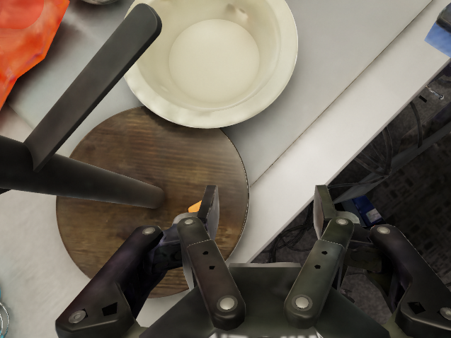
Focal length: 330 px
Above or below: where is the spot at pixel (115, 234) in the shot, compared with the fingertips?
Below

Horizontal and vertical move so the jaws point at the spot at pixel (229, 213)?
3.4 centimetres left and 5.5 centimetres down

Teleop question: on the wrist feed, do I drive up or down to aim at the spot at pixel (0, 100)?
Up

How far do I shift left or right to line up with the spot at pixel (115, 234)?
13.1 centimetres left

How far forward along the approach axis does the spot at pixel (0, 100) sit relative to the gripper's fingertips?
12.2 centimetres

